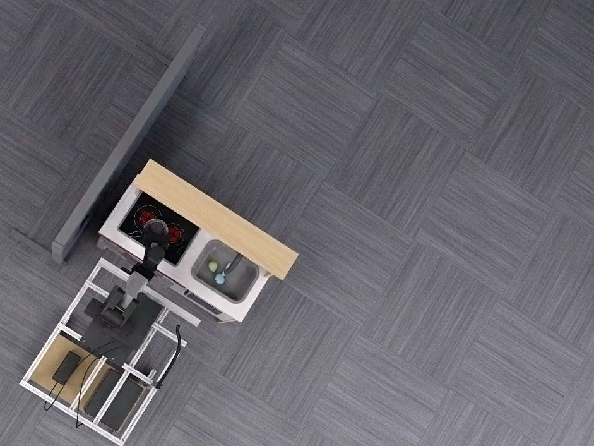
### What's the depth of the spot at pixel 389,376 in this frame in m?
It's roughly 5.52 m from the lens.

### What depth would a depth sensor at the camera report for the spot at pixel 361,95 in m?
Looks like 5.64 m.

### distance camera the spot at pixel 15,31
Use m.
The spot at pixel 15,31 sits about 5.36 m away.

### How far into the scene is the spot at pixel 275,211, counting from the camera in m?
Close to 5.50 m.

